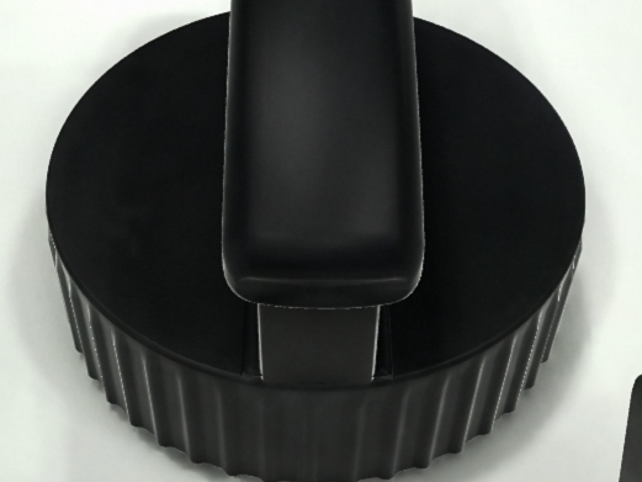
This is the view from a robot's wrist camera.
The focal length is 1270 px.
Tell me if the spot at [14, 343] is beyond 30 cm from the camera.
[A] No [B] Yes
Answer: A
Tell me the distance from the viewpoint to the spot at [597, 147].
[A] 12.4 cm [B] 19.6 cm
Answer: B
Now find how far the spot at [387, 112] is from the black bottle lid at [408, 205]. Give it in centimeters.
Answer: 0.8 cm
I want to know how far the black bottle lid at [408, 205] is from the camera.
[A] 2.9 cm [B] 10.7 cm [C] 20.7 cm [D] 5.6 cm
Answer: B
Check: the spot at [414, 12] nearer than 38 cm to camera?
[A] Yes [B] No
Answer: A
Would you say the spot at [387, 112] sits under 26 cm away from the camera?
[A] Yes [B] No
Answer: A
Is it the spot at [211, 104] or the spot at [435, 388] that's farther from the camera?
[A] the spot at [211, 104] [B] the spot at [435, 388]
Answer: A
